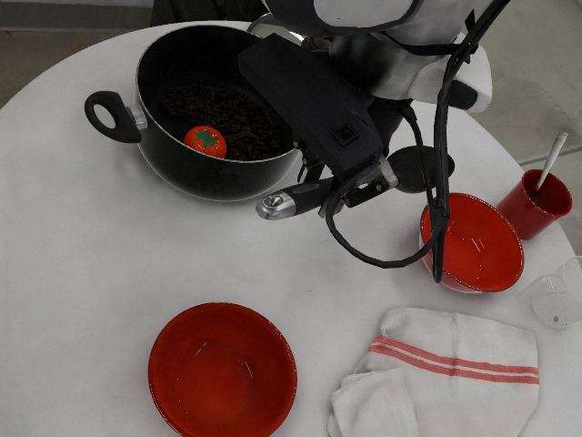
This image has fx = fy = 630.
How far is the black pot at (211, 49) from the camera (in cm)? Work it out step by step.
Physical span ≈ 25.1 cm
Edges: (147, 46), (269, 189)
Span in the image = √((269 - 147)² + (189 - 46)²) = 188 px
Depth = focal length · physical span / span in the image = 630 · 25.1 / 188 = 84.1 cm
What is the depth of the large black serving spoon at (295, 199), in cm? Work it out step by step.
Physical span ≈ 2.9 cm
Edges: (291, 185), (300, 213)
Span in the image = √((300 - 291)² + (213 - 185)²) = 29 px
Depth = focal length · physical span / span in the image = 630 · 2.9 / 29 = 63.0 cm
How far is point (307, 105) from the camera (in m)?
0.458
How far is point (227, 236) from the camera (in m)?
0.839
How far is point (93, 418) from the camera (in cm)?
66.7
